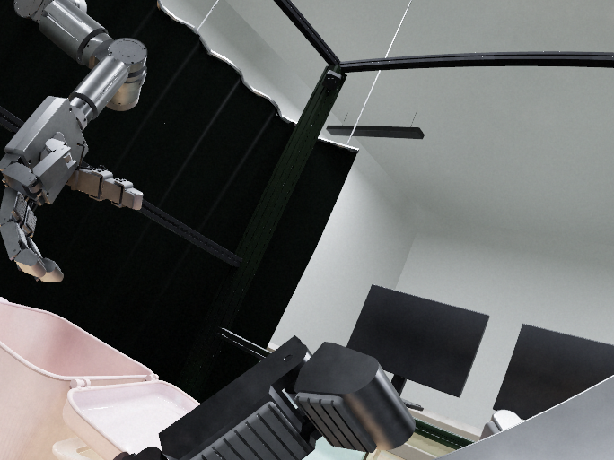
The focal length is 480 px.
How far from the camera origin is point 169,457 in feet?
0.379

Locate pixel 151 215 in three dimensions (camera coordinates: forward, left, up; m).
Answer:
(1.574, 0.533, 0.047)

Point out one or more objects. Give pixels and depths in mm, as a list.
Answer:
- pink storage box (97, 403): 337 mm

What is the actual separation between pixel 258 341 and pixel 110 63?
1.579 m

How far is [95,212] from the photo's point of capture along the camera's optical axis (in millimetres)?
1718

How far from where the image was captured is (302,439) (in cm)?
12.2

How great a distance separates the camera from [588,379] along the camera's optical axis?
147.3 cm

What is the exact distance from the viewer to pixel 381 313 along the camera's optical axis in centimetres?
212.9

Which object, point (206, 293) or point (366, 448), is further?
point (206, 293)

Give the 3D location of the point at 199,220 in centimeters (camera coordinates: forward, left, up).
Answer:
(201.6, 46.1, 4.1)

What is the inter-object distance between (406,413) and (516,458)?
0.191 feet

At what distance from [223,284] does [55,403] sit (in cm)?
162.9

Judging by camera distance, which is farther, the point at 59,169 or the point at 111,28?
the point at 111,28

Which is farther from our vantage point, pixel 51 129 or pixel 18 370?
pixel 51 129

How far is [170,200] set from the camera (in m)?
1.917

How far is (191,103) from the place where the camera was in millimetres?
1844

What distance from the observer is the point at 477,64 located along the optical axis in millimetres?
1687

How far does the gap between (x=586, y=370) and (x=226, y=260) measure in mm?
1442
